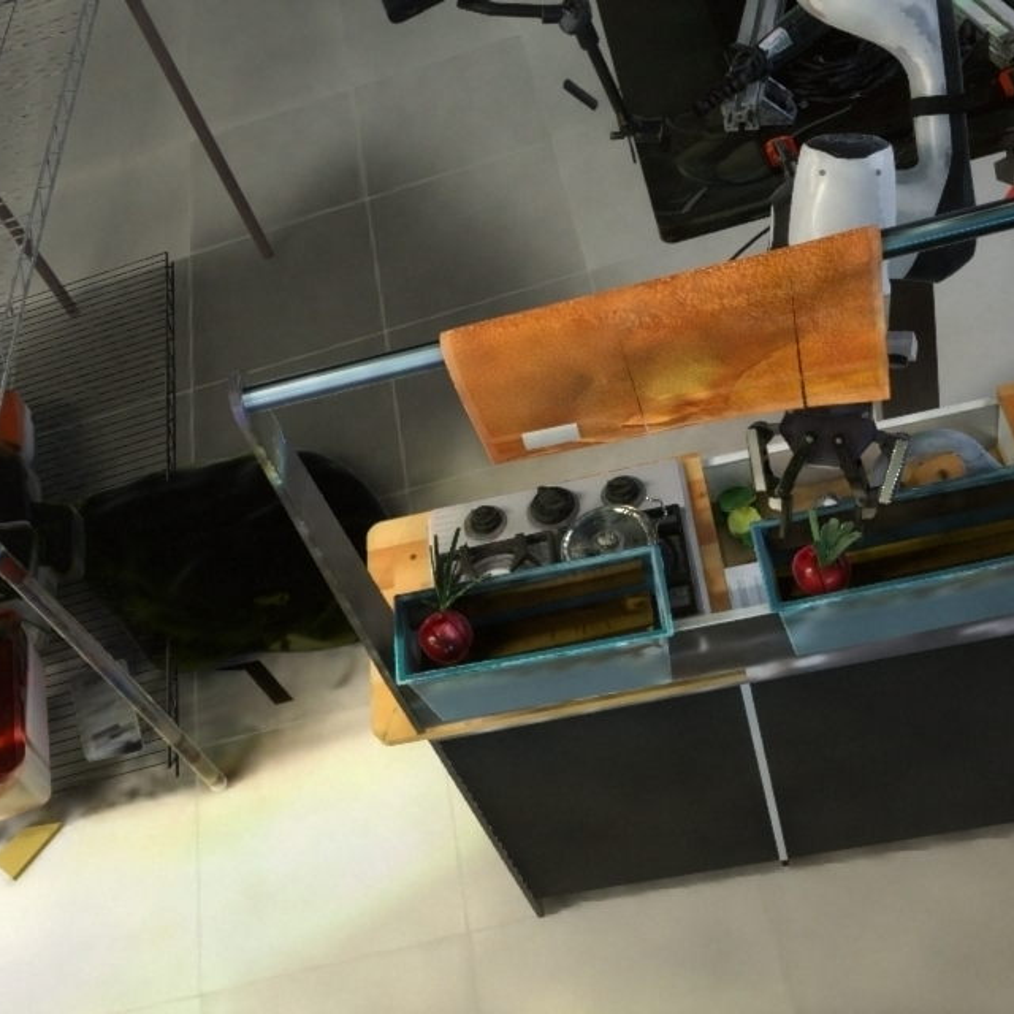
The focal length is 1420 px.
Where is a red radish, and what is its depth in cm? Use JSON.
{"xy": [819, 572], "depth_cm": 127.5}
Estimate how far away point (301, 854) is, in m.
2.101
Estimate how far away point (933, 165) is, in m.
1.245
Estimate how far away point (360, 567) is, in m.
1.376
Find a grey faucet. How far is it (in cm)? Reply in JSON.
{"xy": [981, 458], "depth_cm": 128.3}
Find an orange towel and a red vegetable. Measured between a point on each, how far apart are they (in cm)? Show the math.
Orange towel: at (539, 377), depth ≈ 110.8 cm
Red vegetable: at (452, 631), depth ≈ 135.1 cm
Offset across the image ≈ 22.9 cm
Depth offset = 135.1 − 110.8 = 24.3 cm
Total distance = √(offset across the image² + depth offset²) = √(22.9² + 24.3²) = 33.4 cm
